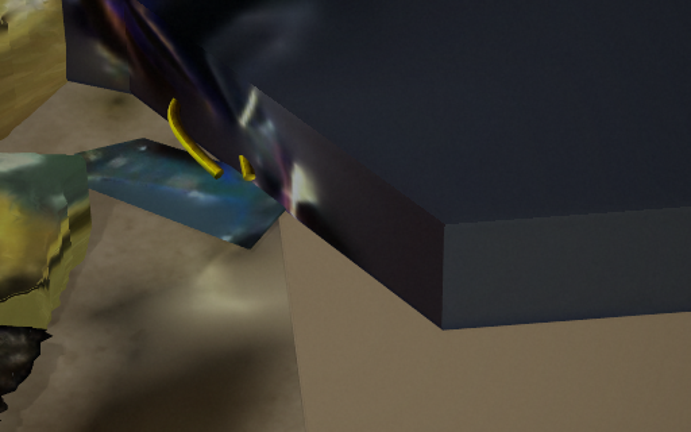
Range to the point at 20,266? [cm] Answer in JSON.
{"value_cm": 104.3}

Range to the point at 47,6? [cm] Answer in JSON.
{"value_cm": 115.6}

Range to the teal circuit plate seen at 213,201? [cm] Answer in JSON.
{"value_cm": 112.6}

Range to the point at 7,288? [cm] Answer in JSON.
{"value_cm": 103.7}

